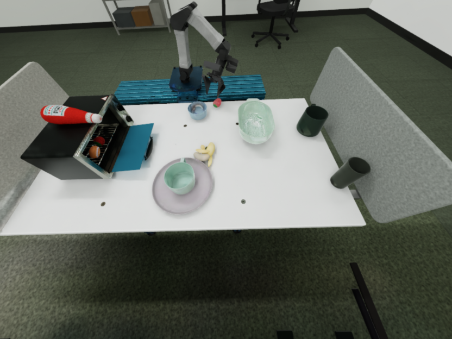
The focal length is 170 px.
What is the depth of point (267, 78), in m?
2.230
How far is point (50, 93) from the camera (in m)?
0.907
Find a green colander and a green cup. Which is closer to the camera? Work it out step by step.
Green colander: at (267, 120), depth ≈ 93.5 cm
Green cup: at (179, 175), depth ≈ 78.1 cm
Depths: 78.1 < 93.5
Answer: green cup
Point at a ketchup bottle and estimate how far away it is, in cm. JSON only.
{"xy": [51, 117], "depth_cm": 66.7}
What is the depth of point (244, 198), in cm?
71.5
